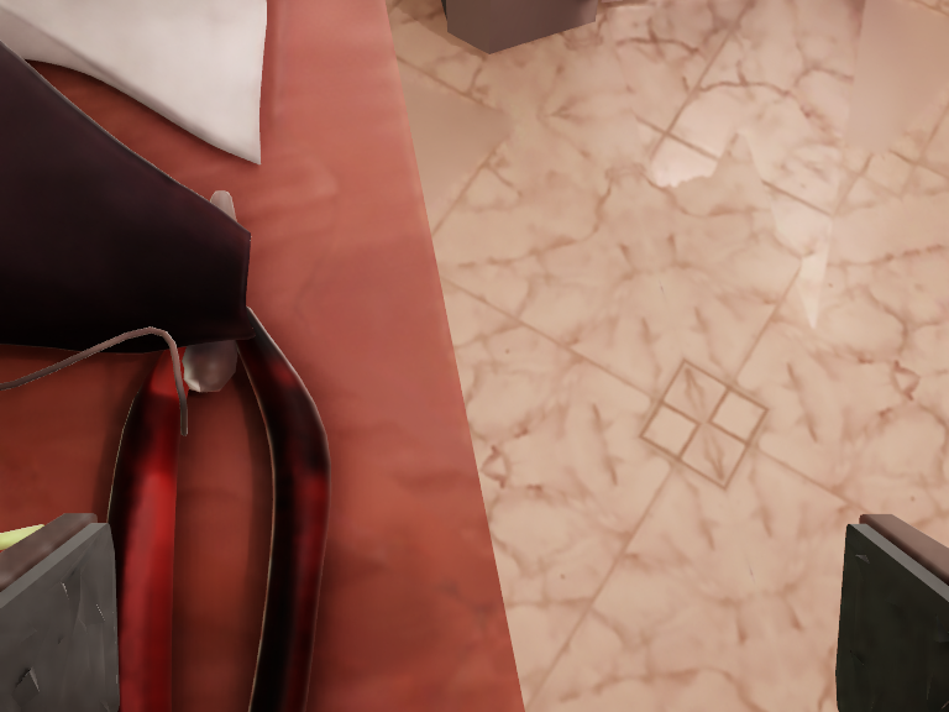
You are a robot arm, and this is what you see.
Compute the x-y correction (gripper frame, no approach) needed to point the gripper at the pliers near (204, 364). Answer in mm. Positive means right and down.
(-60, -17)
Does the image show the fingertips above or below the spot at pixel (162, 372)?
below
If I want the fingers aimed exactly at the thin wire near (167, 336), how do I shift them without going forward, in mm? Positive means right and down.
(-61, -26)
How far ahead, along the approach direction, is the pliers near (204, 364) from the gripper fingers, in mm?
97
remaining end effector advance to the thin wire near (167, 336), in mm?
75
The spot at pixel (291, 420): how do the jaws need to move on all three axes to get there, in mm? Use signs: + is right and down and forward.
(-40, -6, 89)
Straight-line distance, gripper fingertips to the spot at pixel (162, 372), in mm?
118
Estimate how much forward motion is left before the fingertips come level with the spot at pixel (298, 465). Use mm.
84
